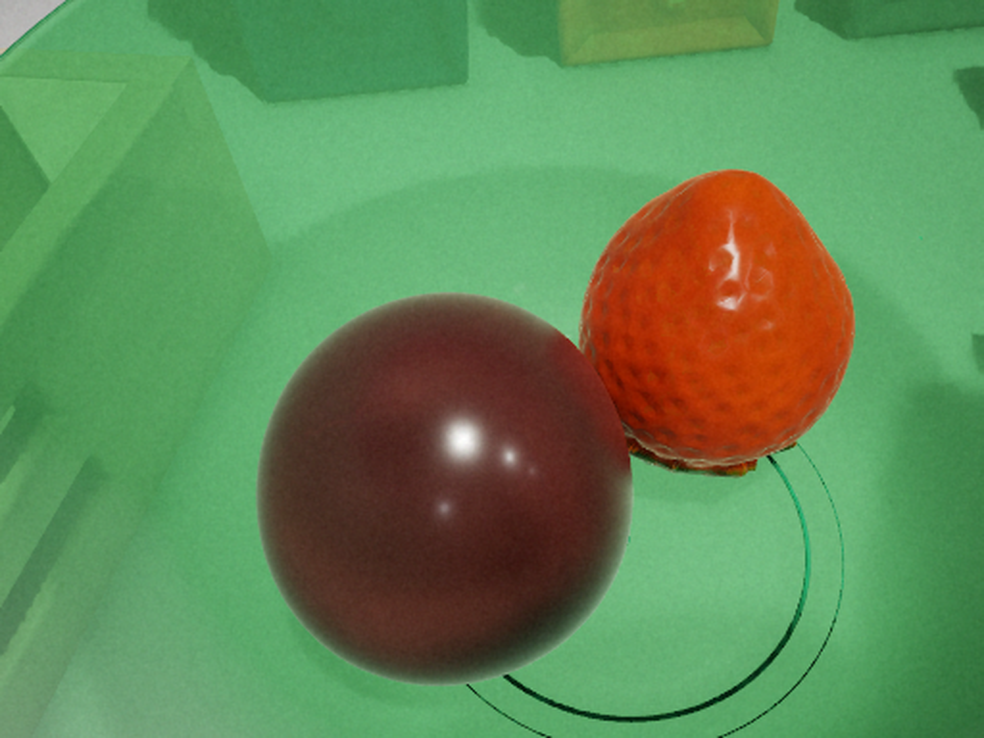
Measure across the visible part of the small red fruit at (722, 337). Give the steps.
Actual size ≈ 4.2 cm
Endpoints: (653, 199), (779, 451)
Size in the image = sqrt((779 - 653)^2 + (451 - 199)^2) = 282 px
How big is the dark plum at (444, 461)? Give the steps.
Actual size ≈ 5.0 cm
Endpoints: (444, 292), (444, 686)
Size in the image = 686 - 292 = 394 px
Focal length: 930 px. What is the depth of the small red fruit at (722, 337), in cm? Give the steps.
Distance from the camera = focal length * actual size / size in the image = 930 * 4.2 / 282 = 13.9 cm
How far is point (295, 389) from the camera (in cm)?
12.1
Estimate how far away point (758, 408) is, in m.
0.13
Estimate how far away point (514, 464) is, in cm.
10.8
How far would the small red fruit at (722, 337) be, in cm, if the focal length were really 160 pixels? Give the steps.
Distance from the camera = focal length * actual size / size in the image = 160 * 4.2 / 282 = 2.4 cm
